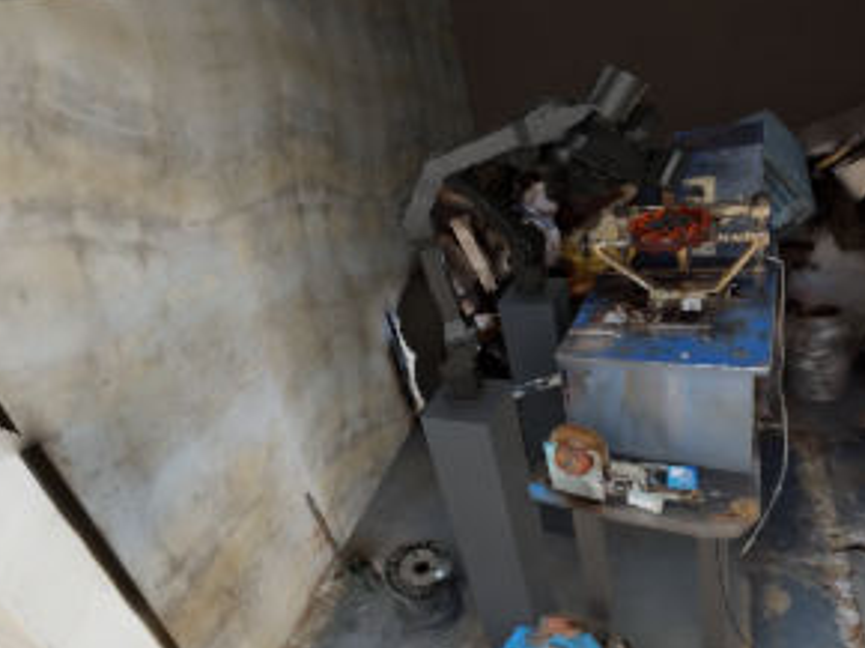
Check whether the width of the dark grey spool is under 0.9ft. yep
